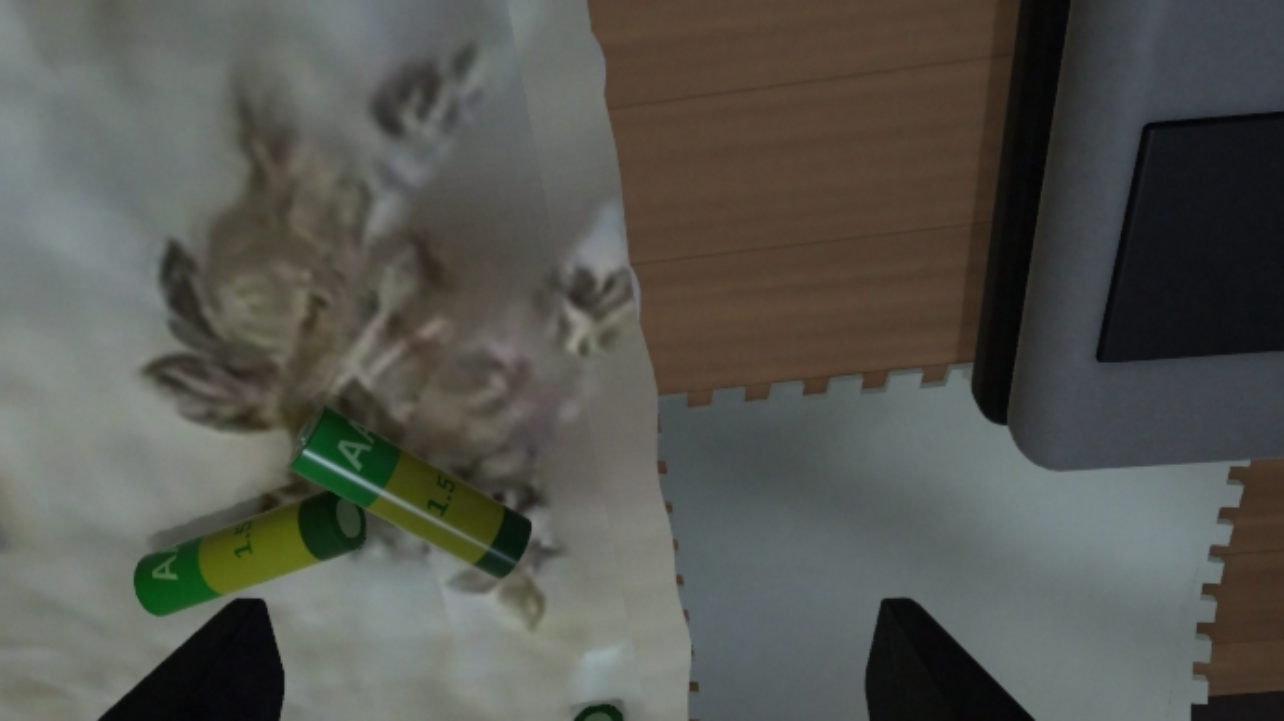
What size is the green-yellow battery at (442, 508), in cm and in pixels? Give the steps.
Real span ≈ 5.1 cm
Endpoints: (299, 432), (523, 551)
Span in pixels = √((523 − 299)² + (551 − 432)²) = 254 px
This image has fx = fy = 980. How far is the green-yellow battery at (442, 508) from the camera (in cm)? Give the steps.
Depth = focal length × real span / span in pixels = 980 × 5.1 / 254 = 19.7 cm
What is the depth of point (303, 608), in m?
0.229
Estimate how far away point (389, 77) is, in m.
0.160
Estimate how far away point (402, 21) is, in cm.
15.5
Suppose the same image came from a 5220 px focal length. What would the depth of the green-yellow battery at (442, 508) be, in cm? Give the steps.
Depth = focal length × real span / span in pixels = 5220 × 5.1 / 254 = 104.8 cm
